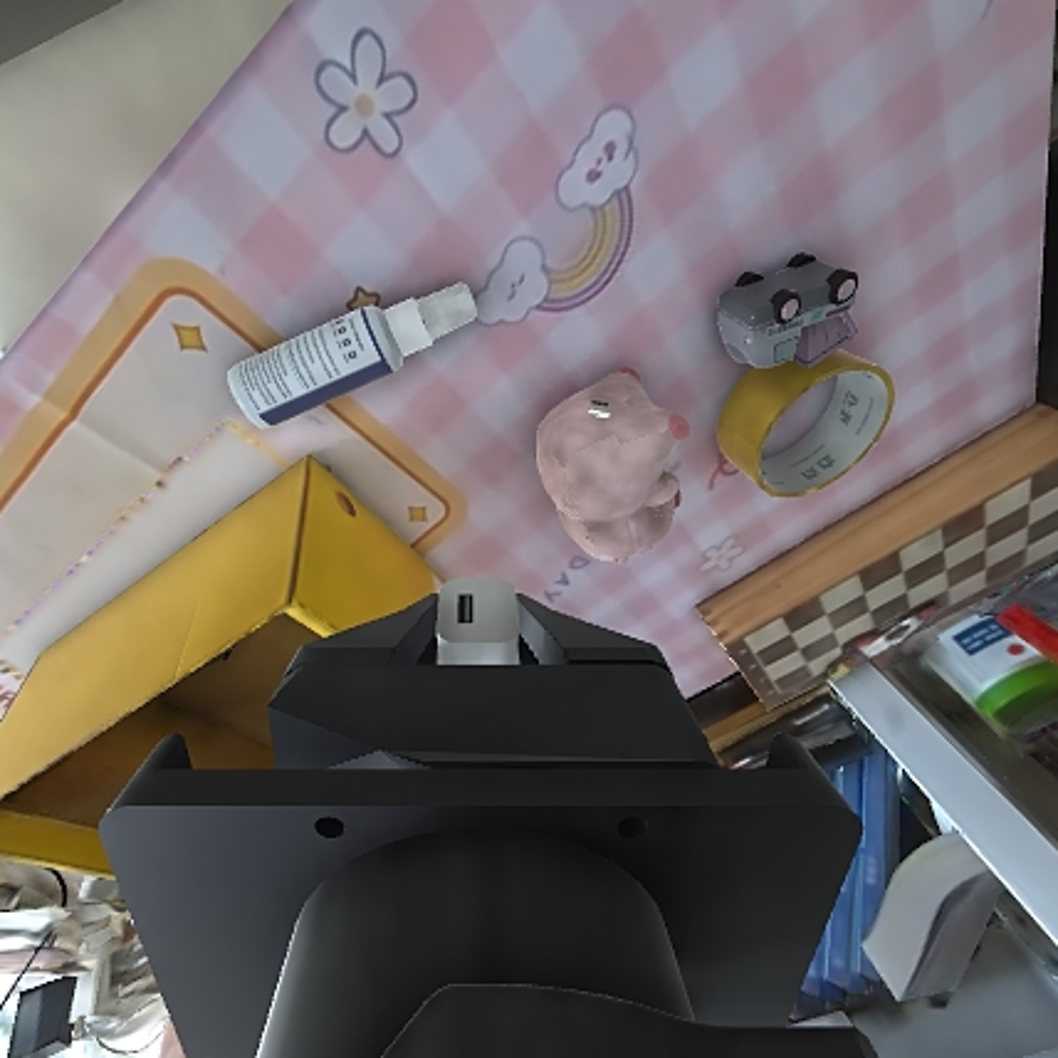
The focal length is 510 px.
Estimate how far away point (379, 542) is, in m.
0.298
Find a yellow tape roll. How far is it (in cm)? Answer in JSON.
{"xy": [742, 446], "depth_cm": 30.5}
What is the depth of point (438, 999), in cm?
4.5
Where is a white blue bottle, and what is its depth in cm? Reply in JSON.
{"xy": [325, 376], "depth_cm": 22.9}
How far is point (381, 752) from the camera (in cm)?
8.1
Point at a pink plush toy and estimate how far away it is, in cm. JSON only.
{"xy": [596, 470], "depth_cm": 24.6}
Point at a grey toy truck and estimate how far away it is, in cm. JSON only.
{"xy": [799, 320], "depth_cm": 25.4}
